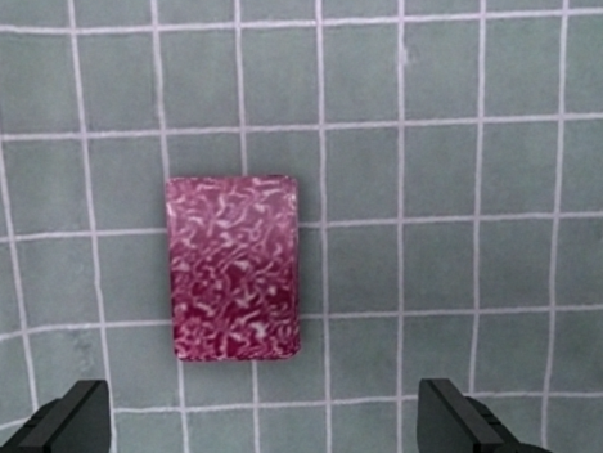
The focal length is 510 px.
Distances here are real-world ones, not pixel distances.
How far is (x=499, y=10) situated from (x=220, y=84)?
135 millimetres

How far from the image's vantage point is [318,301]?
0.260 m

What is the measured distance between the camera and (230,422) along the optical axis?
26.4 centimetres

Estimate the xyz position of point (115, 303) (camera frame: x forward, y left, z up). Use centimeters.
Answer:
(25.5, 9.6, -3.9)

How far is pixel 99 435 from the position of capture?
0.127m

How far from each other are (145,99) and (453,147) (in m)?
0.150

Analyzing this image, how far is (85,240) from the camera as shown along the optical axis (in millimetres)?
251

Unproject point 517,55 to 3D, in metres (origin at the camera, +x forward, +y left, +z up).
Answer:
(0.254, -0.102, 0.080)

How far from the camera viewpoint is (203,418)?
0.263 metres

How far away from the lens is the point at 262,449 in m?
0.266

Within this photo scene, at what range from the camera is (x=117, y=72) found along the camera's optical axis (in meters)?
0.244

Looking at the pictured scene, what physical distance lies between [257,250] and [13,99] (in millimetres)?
133

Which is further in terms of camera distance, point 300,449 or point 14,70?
point 300,449

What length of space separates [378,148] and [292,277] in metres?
0.075

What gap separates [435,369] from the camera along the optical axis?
269 millimetres

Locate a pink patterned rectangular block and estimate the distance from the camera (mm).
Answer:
[211, 260], 240 mm
